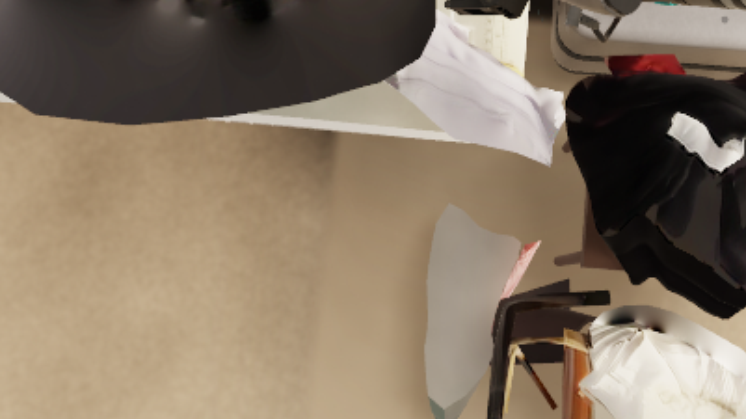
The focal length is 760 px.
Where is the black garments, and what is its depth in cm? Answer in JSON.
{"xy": [678, 203], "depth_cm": 94.0}
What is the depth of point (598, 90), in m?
1.05
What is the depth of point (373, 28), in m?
0.58
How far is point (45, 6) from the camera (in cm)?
57.0
